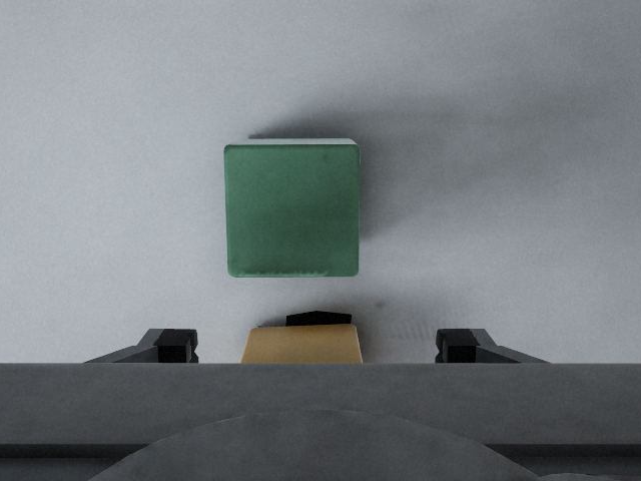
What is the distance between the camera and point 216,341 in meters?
0.279

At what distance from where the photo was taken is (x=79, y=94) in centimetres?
25.6

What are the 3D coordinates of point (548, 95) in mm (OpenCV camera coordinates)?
(94, -60, 258)

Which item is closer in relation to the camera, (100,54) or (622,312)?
(100,54)

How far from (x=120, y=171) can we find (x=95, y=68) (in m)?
0.043

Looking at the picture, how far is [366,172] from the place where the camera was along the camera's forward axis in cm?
26.4

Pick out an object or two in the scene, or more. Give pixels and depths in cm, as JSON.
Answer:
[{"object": "green block", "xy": [308, 182], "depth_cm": 21.6}]

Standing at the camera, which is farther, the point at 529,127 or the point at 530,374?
the point at 529,127

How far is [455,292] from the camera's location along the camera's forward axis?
275mm

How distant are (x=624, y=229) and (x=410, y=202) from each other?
9.4 centimetres

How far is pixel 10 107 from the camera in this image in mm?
257

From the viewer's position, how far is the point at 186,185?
0.867 feet

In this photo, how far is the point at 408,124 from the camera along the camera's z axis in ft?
0.853

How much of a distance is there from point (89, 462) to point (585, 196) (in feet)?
0.744

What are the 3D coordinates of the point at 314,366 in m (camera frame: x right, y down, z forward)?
(-0.001, 0.029, 0.145)

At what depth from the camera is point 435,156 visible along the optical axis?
0.862 ft

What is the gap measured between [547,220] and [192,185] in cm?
15.2

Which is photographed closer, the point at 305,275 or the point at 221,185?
the point at 305,275
